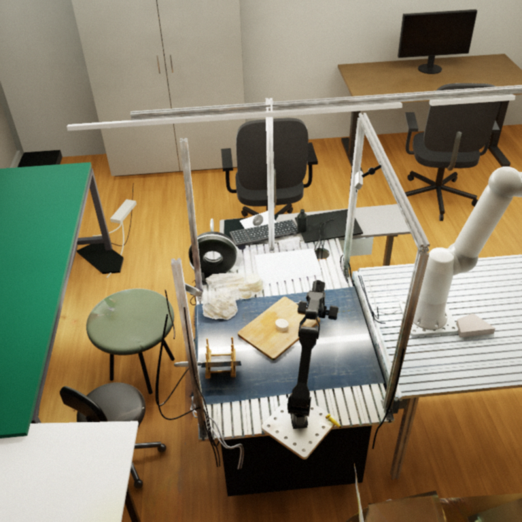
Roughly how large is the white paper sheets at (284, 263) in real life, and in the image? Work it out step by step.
True span ≈ 33.0 cm
Opposite edges: (257, 268), (317, 259)
Span in pixels = √((317 − 257)² + (268 − 259)²) = 61 px
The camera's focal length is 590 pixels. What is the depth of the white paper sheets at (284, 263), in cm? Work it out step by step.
Distance = focal length × true span ÷ span in pixels = 590 × 33.0 ÷ 61 = 319.2 cm
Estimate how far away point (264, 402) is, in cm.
249.3
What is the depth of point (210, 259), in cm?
306.6
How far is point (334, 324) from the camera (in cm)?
281.7
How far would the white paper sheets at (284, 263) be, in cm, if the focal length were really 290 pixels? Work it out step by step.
Distance = focal length × true span ÷ span in pixels = 290 × 33.0 ÷ 61 = 156.9 cm
